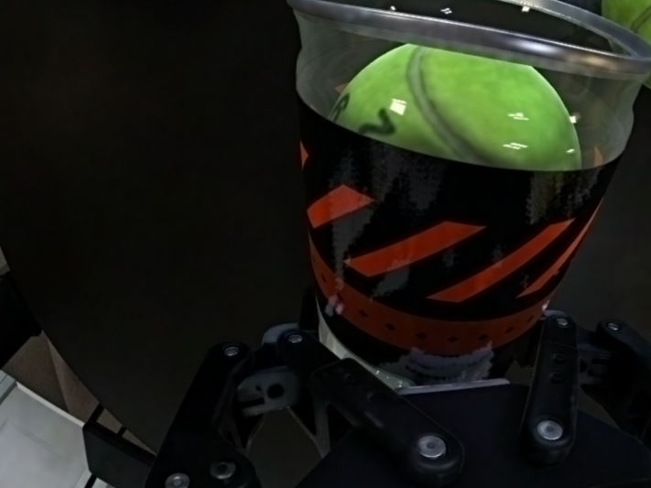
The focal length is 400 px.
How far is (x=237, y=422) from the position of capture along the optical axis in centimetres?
11.0

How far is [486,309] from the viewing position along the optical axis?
7.5 centimetres

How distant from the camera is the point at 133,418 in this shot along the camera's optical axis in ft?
1.14

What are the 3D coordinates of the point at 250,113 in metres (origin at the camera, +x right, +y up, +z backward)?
(-0.040, 0.067, -0.196)

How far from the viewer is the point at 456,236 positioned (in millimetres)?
63

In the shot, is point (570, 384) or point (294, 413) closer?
point (570, 384)

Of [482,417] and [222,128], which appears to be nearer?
[482,417]

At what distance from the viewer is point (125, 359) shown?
0.30m

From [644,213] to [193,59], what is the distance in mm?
264

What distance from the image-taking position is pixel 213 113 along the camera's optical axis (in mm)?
199

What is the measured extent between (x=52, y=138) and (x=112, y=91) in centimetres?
6.6

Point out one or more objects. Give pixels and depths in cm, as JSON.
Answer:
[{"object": "chair", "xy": [117, 463], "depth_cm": 106.2}, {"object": "tennis ball can", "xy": [410, 233], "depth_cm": 6.6}]

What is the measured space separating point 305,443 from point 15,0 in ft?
1.36

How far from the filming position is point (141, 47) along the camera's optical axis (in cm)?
18.8

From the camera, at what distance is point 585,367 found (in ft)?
0.35

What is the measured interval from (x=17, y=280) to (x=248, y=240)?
255 mm

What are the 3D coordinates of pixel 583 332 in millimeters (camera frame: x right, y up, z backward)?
(87, -29, -111)

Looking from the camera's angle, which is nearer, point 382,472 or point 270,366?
point 382,472
